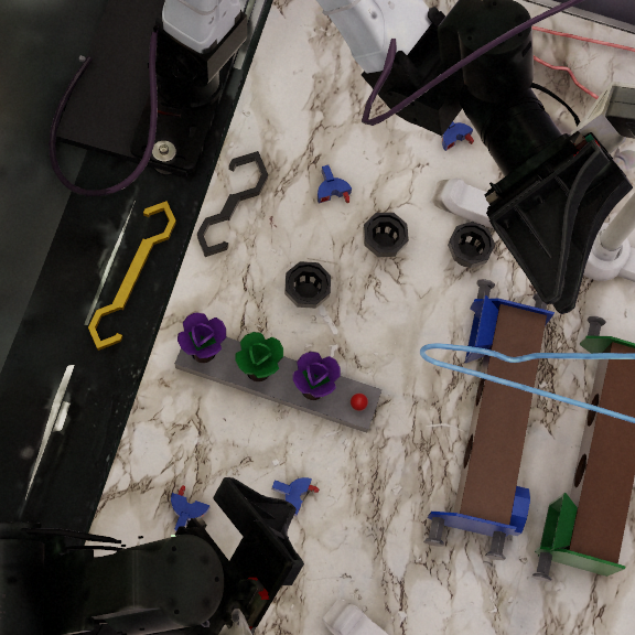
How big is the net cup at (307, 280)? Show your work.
Real size ~ 4.8 cm
Opposite edges: (306, 307), (309, 262)
Size in the image = sqrt((309 - 306)**2 + (307 - 262)**2) = 45 px
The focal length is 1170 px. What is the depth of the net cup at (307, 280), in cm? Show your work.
Distance = focal length * real size / size in the image = 1170 * 4.8 / 45 = 124.8 cm
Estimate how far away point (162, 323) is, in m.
1.194
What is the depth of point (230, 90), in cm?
129.2
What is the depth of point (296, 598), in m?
1.127
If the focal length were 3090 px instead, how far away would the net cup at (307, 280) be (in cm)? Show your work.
Distance = focal length * real size / size in the image = 3090 * 4.8 / 45 = 329.6 cm
